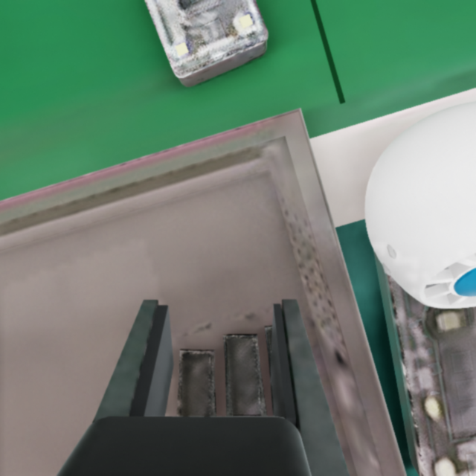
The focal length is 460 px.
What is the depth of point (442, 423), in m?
0.181
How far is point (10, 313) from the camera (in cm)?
20.9
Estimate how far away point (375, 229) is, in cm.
14.1
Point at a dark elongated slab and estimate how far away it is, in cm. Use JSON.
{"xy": [190, 402], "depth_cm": 20.3}
